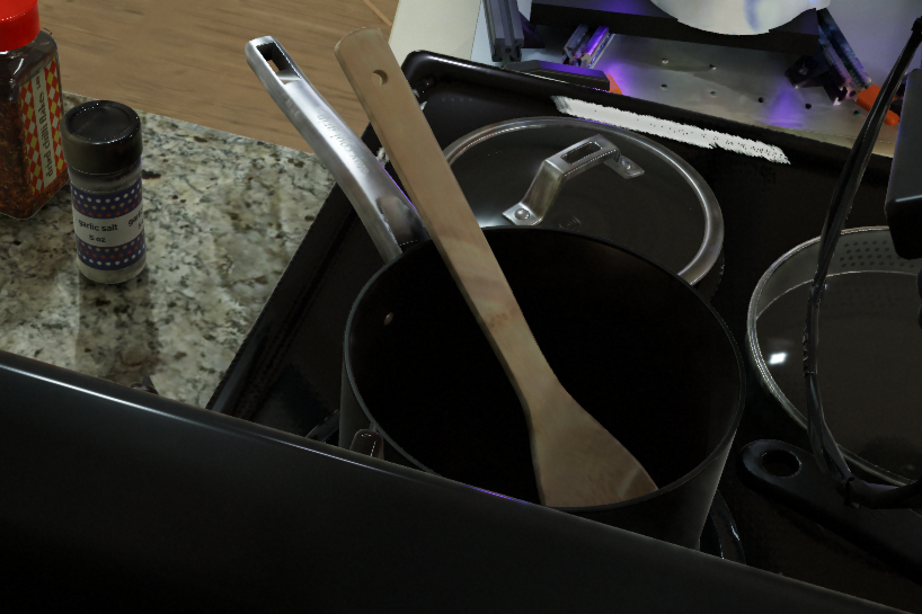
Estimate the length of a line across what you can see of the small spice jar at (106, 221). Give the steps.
Physical size ≈ 4.2 cm
Edges: (74, 225), (144, 217)
Apparent size = sqrt((144 - 74)^2 + (225 - 217)^2) = 70 px
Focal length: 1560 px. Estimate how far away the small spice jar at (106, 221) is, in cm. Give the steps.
Depth = focal length * physical size / apparent size = 1560 * 4.2 / 70 = 93.6 cm
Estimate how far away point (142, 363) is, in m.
0.920
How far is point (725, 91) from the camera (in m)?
1.332
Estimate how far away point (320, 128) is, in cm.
80.9
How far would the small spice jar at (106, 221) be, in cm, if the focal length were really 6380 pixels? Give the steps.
Depth = focal length * physical size / apparent size = 6380 * 4.2 / 70 = 382.8 cm
